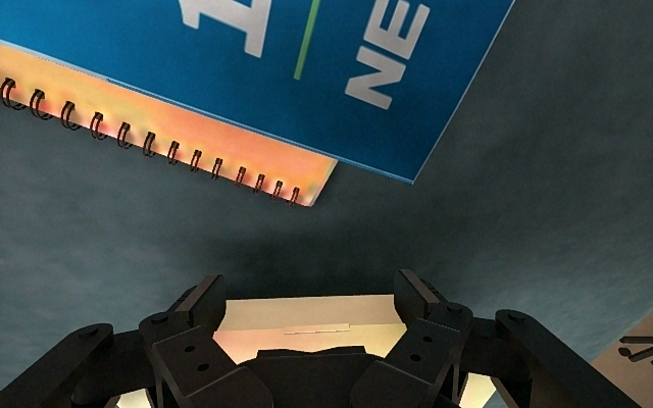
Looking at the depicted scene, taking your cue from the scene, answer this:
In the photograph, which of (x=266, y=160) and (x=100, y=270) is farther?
(x=100, y=270)

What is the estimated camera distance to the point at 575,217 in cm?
15.2

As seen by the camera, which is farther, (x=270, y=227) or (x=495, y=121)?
(x=270, y=227)

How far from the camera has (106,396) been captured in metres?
0.09

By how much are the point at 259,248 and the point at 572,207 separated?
16.7 cm

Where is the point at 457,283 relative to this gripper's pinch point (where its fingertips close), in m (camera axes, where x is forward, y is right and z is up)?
(0.031, 0.092, -0.008)

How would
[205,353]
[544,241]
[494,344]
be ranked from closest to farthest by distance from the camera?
[205,353]
[494,344]
[544,241]

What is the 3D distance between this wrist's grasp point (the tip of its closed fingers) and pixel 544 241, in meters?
0.14

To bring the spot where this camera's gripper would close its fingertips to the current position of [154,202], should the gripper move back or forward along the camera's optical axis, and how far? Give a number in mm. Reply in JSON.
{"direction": "back", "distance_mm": 18}

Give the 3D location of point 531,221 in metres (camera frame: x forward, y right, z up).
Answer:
(0.152, 0.111, -0.010)

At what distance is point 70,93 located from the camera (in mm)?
94

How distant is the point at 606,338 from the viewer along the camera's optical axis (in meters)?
0.23

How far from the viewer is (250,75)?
0.05 metres

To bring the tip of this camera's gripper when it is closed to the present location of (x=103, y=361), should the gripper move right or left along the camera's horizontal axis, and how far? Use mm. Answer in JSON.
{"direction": "left", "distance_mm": 58}

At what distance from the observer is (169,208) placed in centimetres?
13.3

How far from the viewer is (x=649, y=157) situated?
132mm

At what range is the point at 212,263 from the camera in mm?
156

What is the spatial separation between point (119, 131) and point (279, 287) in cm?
11.3

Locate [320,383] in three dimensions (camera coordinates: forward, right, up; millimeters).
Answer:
(68, -1, -43)

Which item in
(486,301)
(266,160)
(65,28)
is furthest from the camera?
(486,301)

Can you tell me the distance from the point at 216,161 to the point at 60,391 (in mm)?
78

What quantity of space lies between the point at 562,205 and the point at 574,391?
114 millimetres

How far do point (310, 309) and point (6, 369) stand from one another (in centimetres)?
24.5

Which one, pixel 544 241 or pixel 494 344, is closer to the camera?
pixel 494 344

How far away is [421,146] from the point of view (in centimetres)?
6.4

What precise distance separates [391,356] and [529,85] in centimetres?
11.2

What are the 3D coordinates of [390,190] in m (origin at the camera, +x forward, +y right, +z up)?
(0.134, 0.030, 0.007)
